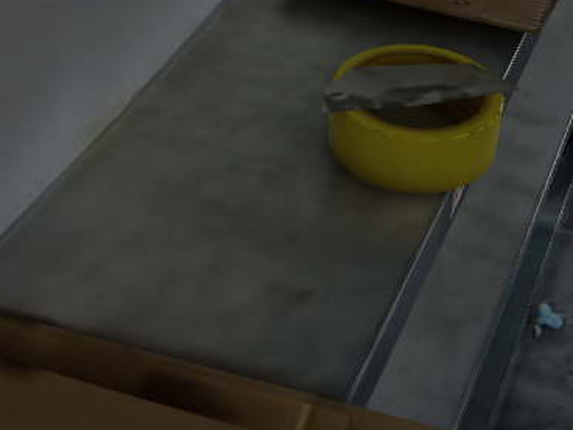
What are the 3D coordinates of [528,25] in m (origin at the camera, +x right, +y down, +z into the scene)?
(0.156, -0.122, 0.706)

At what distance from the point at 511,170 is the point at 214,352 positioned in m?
0.830

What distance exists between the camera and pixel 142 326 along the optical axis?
52.0cm

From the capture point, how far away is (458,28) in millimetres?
737

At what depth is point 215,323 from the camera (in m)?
0.522

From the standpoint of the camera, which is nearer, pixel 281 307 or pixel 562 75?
pixel 281 307

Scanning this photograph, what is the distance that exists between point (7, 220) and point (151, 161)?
3.57 inches

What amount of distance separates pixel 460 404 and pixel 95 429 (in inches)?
24.18

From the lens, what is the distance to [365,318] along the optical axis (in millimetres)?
526

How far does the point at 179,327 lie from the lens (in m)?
0.520

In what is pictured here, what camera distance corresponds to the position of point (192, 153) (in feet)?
2.044

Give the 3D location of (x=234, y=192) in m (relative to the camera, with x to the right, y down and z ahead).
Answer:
(-0.028, -0.012, 0.597)

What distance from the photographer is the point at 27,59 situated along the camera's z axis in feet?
1.713

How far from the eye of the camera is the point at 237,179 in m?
0.606

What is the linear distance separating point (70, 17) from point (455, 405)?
593 millimetres

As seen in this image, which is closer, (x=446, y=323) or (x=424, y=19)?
(x=424, y=19)

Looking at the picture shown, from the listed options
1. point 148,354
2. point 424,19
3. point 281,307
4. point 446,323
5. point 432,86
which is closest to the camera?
point 148,354
